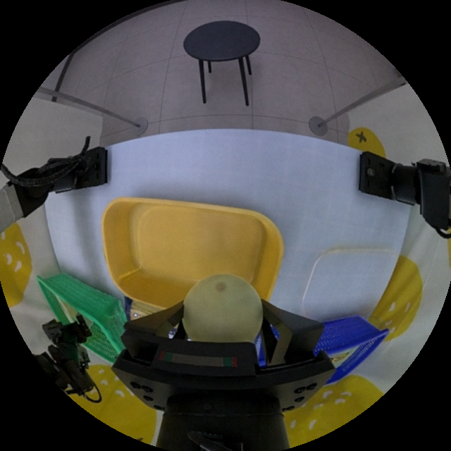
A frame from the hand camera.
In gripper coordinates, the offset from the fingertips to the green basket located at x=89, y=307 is 11.7 inches to the left, 4.6 inches down and 2.8 inches forward.
